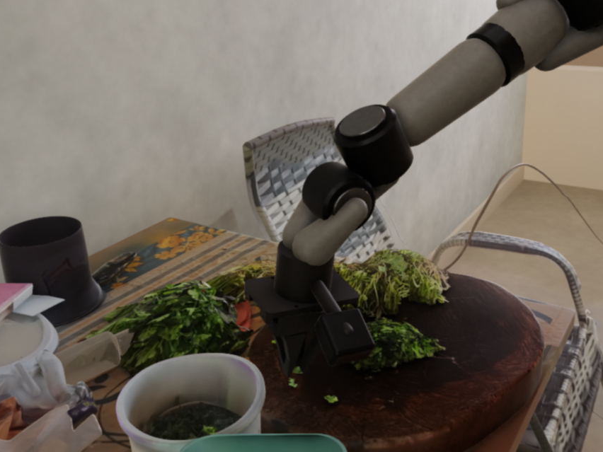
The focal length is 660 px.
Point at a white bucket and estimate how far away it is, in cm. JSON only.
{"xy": [163, 378], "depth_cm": 73.5}
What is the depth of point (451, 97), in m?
0.627
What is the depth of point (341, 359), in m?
0.571
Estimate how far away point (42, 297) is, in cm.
99.7
